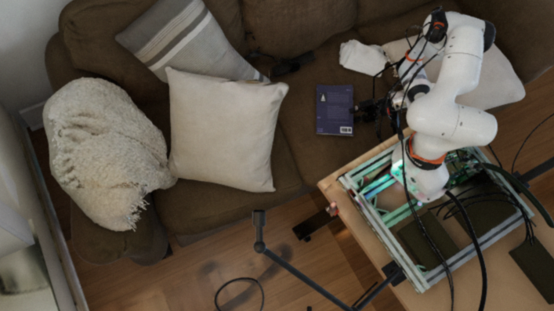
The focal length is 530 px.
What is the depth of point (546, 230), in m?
1.82
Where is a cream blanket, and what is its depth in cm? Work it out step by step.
Pixel: (106, 170)
Edges: (53, 94), (144, 196)
Apparent span = √((144 − 53)² + (196 − 94)²) = 137 px
True span ≈ 48.9 cm
Depth = focal length × true span ÷ apparent span = 530 × 48.9 ÷ 137 = 189.2 cm
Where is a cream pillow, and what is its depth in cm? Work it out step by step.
Pixel: (240, 132)
Edges: (170, 123), (273, 137)
Apparent span = √((273 − 170)² + (137 − 123)²) = 104 px
True span ≈ 38.6 cm
Depth = focal length × true span ÷ apparent span = 530 × 38.6 ÷ 104 = 196.7 cm
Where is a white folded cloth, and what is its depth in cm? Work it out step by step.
Pixel: (357, 52)
Edges: (340, 50), (385, 63)
Apparent span = √((385 − 340)² + (63 − 50)²) = 47 px
True span ≈ 20.8 cm
Depth = focal length × true span ÷ apparent span = 530 × 20.8 ÷ 47 = 234.6 cm
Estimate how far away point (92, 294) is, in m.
2.35
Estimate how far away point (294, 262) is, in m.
2.46
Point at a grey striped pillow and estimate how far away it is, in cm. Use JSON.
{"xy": [175, 16], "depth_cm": 187.1}
